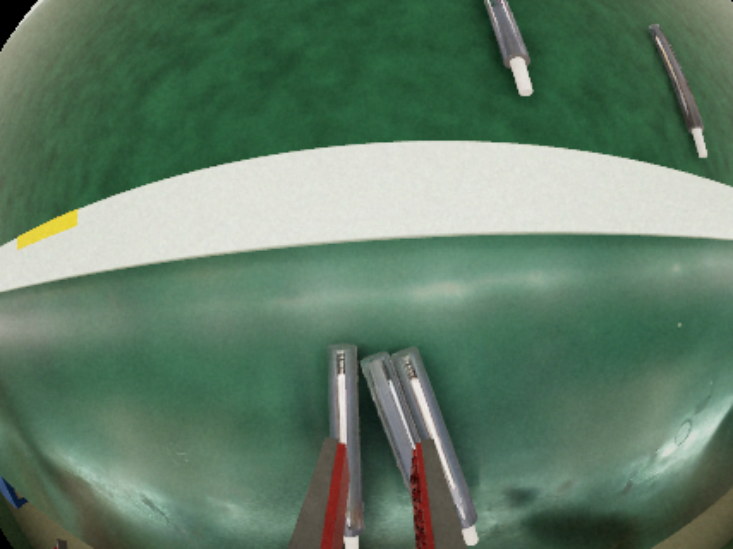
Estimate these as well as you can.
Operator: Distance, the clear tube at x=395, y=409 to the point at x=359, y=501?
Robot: 2.3 inches
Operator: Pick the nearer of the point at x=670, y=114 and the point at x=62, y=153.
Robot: the point at x=670, y=114
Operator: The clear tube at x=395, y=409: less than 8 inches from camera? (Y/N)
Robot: Y
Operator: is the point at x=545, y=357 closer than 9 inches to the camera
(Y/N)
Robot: Y
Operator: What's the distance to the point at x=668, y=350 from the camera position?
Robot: 5.2 inches
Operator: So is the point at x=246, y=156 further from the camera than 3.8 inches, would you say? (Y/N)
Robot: Y
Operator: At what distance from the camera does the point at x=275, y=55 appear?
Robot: 5.9 inches
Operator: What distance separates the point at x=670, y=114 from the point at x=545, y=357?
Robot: 8.7 inches
